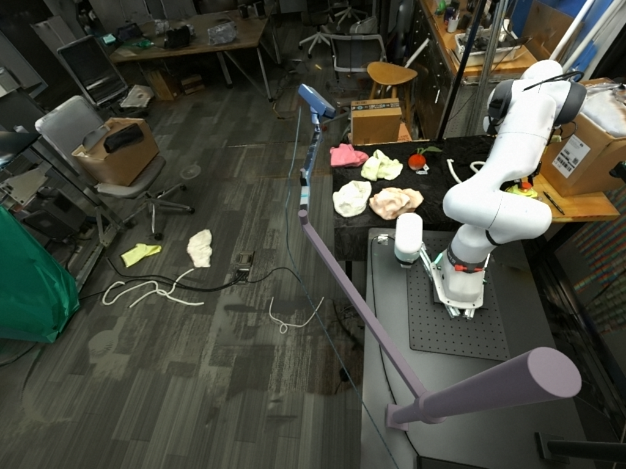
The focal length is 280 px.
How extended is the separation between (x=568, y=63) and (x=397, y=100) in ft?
3.00

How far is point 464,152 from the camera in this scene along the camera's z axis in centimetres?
146.7

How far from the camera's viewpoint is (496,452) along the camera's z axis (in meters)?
0.76

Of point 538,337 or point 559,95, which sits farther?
point 538,337

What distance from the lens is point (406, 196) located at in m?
1.23

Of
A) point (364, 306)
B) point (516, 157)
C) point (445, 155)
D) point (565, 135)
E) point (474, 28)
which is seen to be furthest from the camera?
point (445, 155)

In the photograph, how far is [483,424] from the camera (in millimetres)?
800

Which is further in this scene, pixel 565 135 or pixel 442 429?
pixel 565 135

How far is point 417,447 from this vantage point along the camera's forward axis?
2.576 feet

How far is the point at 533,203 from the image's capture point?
699mm

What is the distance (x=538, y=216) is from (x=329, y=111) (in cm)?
60.3

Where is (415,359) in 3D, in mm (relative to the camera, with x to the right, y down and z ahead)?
(337, 412, 914)

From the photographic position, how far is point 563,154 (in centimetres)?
120.1

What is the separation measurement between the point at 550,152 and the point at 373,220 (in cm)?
86.0

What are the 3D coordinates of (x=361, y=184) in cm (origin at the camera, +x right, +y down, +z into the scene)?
(24.2, -24.8, 138.2)

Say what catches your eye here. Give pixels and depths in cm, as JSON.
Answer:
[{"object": "white rounded casing", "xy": [409, 252], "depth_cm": 91.5}, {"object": "mesh chair", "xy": [358, 49], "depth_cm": 231.9}]

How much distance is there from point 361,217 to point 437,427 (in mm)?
820

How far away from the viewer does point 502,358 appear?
2.885 ft
